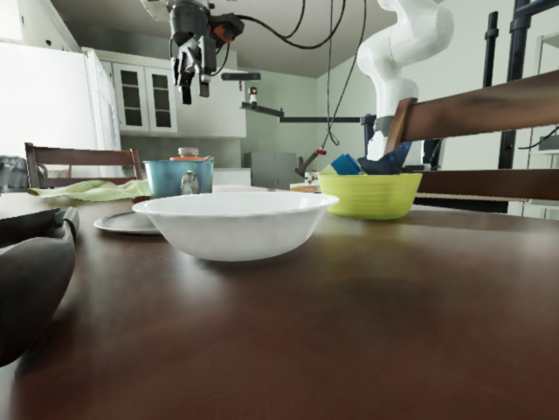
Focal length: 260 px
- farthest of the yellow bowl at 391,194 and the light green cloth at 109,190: The light green cloth
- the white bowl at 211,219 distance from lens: 12.3 centimetres
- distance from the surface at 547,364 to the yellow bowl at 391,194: 20.7 centimetres
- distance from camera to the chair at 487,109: 39.0 centimetres
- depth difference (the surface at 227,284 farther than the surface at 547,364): 5.4 centimetres
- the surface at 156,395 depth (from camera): 6.2 centimetres
